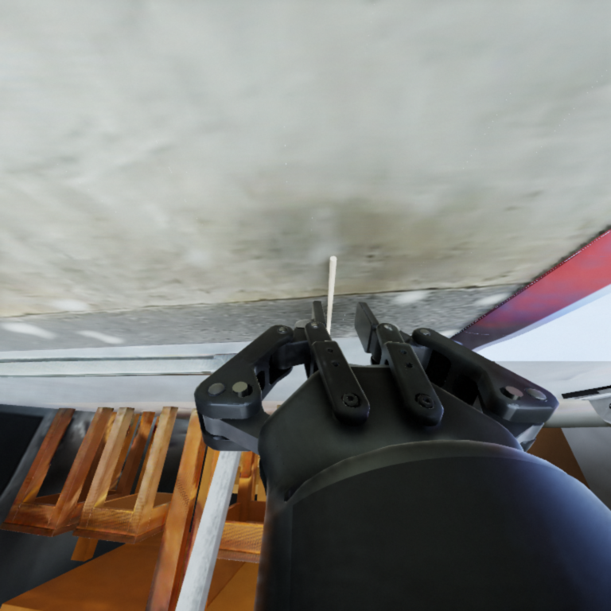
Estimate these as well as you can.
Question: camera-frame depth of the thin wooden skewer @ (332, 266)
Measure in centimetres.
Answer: The image puts the thin wooden skewer @ (332, 266) at a depth of 14.4 cm.

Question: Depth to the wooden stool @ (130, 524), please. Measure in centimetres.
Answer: The wooden stool @ (130, 524) appears at a camera distance of 83.3 cm.

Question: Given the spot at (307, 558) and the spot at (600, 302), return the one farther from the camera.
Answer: Looking at the spot at (307, 558) and the spot at (600, 302), the one further back is the spot at (600, 302).

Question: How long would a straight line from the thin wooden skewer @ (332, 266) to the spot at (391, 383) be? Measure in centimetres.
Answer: Taking depth into account, the thin wooden skewer @ (332, 266) and the spot at (391, 383) are 7.9 cm apart.

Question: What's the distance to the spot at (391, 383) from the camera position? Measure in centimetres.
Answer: In this image, the depth of the spot at (391, 383) is roughly 9.1 cm.

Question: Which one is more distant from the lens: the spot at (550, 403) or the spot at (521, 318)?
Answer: Ranking the spot at (550, 403) and the spot at (521, 318) by depth, the farther comes out as the spot at (521, 318).

